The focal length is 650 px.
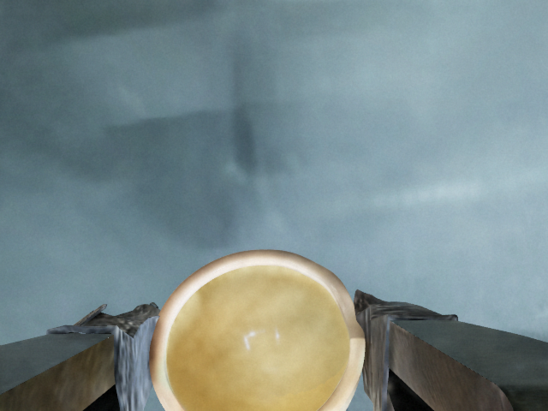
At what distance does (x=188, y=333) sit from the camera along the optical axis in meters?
0.145

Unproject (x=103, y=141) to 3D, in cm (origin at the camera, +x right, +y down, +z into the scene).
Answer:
(-4.8, -1.8, 18.1)

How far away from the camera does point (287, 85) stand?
17.4 cm

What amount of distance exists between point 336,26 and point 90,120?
0.072 meters

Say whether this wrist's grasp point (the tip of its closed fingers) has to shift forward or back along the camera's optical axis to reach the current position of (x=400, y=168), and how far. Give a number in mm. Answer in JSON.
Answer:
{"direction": "forward", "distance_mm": 38}

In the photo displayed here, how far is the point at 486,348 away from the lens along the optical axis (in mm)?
88

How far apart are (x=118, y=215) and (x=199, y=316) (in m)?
0.056

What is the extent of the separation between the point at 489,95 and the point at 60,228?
0.128 meters

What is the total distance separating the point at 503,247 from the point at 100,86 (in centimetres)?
12.5

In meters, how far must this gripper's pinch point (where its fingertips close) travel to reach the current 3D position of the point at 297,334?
0.015

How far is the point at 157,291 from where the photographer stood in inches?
7.81

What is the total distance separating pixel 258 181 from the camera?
0.606 ft

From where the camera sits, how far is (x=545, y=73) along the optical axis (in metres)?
0.172

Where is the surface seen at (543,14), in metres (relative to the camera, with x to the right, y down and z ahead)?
(0.070, -0.049, 0.167)

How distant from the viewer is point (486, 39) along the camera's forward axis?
0.555ft

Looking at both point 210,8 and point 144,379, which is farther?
point 210,8

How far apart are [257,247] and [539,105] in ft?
0.289

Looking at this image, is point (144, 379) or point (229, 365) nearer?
point (144, 379)

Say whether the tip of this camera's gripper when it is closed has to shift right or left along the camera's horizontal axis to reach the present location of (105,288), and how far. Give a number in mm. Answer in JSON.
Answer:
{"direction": "left", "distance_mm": 48}

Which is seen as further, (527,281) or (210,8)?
(527,281)

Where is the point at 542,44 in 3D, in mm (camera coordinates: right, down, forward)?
(71, -42, 170)

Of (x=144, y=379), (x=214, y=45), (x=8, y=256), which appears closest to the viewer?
(x=144, y=379)

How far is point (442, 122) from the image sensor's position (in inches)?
6.99

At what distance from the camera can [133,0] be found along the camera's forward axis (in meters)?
0.167

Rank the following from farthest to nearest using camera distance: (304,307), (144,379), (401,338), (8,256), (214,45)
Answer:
1. (8,256)
2. (214,45)
3. (304,307)
4. (144,379)
5. (401,338)

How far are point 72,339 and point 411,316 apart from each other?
0.191ft

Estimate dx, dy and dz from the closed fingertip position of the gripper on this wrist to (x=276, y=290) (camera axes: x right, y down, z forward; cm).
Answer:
(0.4, -0.5, 0.6)
